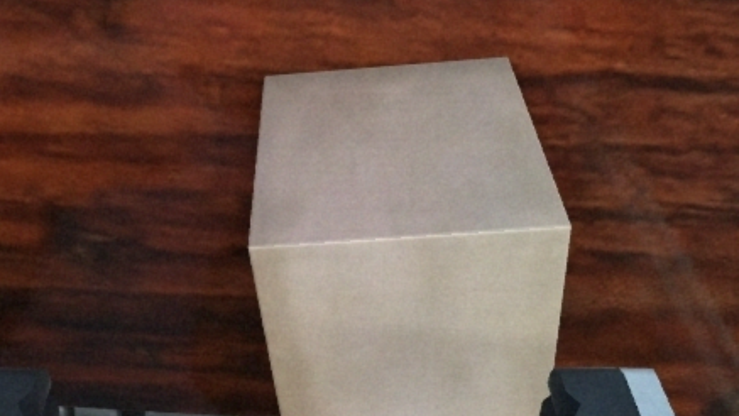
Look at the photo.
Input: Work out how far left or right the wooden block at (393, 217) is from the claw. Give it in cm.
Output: 1.7 cm to the right
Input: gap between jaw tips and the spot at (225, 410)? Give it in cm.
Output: 15.2 cm
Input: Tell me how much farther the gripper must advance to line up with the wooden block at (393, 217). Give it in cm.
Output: 3.0 cm
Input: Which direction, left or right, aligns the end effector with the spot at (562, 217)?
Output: Right
